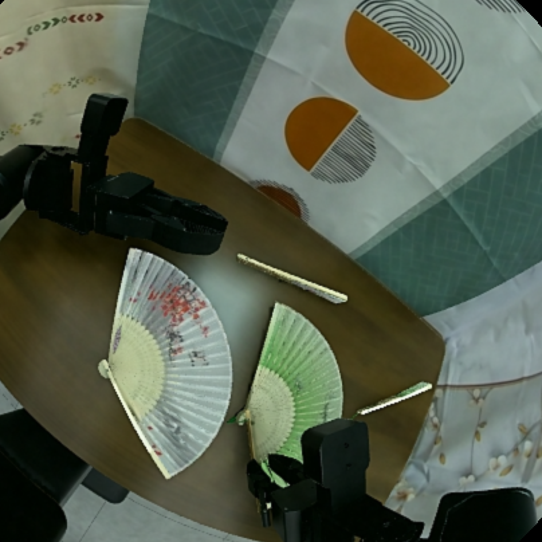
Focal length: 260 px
- How far from the camera would you say the green folding fan at pixel (392,400) is in metres? Number only.
= 0.441
- does the white folding fan at pixel (157,380) exceed 0.8 m in distance from the camera
Yes or no?
= No.
- please estimate depth for pixel (346,489)
[metres] Number only.
= 0.142
